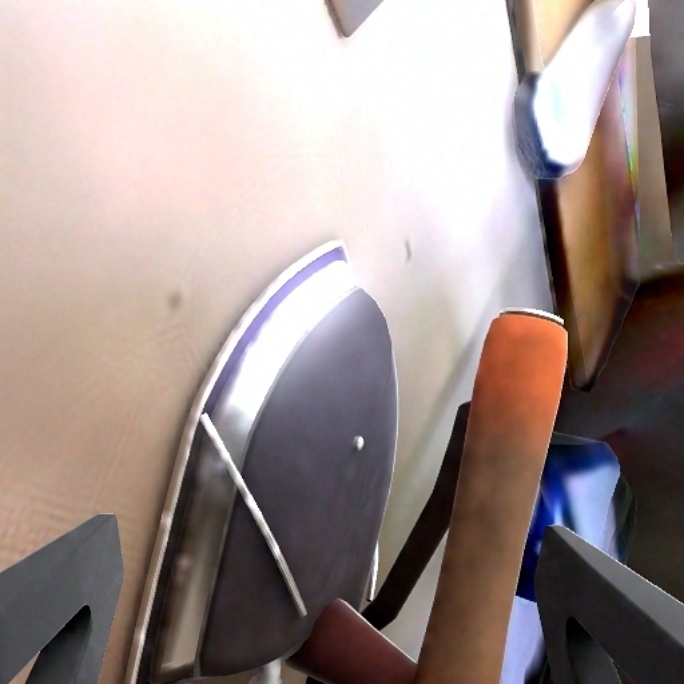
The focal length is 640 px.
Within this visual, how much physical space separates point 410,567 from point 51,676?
24.1cm

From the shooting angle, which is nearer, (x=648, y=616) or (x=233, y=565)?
(x=648, y=616)

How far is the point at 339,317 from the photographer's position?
0.317 m

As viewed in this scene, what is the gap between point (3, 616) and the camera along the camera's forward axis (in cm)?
7.2

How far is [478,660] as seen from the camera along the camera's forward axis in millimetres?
253

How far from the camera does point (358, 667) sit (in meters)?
0.277

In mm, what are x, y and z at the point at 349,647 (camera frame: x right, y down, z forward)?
(3, 134, 282)

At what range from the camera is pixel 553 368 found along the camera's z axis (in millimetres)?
268

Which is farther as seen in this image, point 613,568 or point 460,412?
point 460,412

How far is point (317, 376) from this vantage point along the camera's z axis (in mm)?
294

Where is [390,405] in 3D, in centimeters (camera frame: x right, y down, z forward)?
(2.4, 3.2, 32.3)

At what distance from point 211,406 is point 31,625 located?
206 mm

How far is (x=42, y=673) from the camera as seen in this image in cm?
9.3

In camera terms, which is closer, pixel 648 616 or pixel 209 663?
pixel 648 616

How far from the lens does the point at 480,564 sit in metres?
0.258

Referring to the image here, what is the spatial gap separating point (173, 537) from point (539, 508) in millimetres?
514

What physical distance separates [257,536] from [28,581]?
20.2cm
